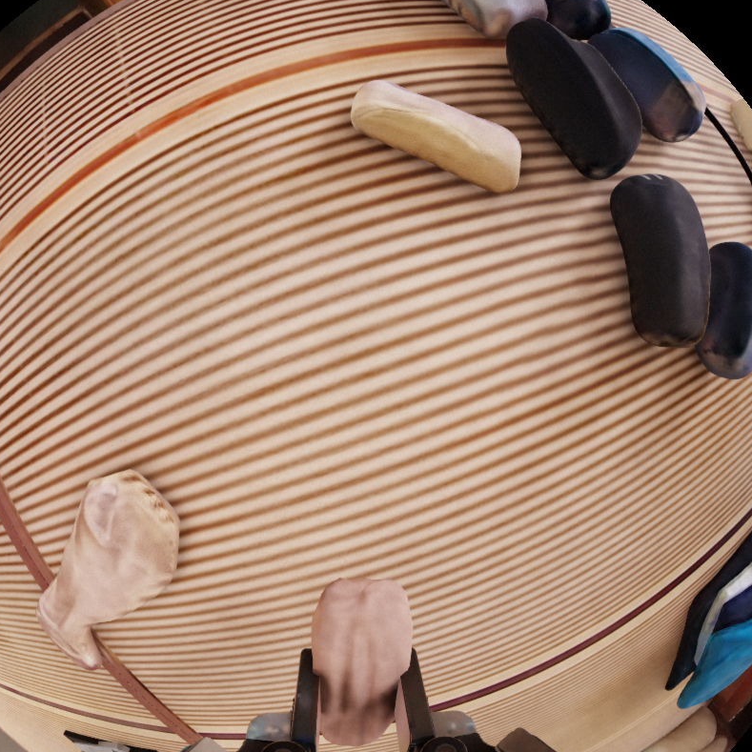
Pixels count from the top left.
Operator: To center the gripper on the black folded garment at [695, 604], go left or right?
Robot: right
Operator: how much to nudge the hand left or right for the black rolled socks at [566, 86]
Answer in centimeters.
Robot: right: 8.9 centimeters
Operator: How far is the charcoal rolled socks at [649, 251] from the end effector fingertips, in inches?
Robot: 8.1 inches
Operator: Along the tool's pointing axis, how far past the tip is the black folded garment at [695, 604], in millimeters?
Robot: 58 millimeters
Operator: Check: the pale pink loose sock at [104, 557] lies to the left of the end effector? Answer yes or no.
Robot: yes
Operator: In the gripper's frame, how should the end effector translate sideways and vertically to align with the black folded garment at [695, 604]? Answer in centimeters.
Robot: right: 33.3 centimeters, down: 10.7 centimeters
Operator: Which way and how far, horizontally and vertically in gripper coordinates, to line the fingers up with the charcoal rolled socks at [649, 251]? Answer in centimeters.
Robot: right: 13.2 centimeters, up: 15.6 centimeters
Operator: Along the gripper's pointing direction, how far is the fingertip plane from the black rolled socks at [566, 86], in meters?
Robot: 0.021 meters
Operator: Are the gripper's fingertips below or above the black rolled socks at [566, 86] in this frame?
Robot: below
